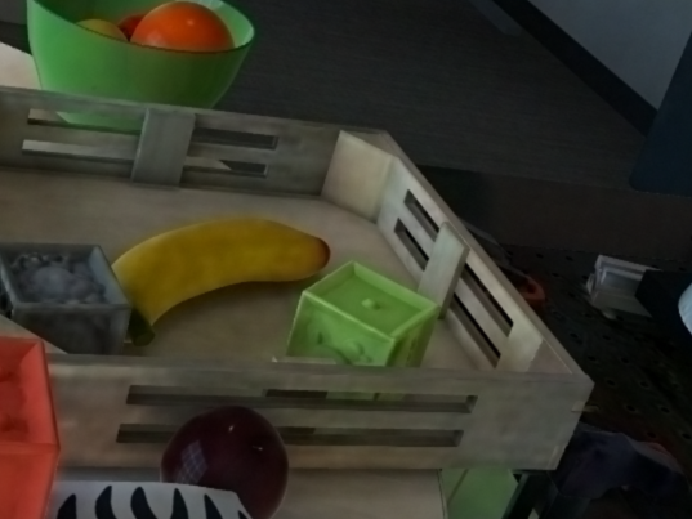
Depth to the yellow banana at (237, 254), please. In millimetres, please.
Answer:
Along the camera's viewing axis, the yellow banana at (237, 254) is 720 millimetres out.
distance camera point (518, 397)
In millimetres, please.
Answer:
The camera is separated from point (518, 397) by 652 millimetres.
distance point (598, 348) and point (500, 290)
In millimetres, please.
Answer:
The real-world distance between point (598, 348) and point (500, 290) is approximately 171 millimetres.
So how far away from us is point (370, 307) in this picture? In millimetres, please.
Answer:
The estimated depth of point (370, 307) from the camera is 668 millimetres.
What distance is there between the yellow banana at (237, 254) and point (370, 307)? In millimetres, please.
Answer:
The real-world distance between the yellow banana at (237, 254) and point (370, 307) is approximately 92 millimetres.
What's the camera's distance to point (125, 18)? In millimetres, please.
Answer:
Point (125, 18) is at a depth of 915 millimetres.
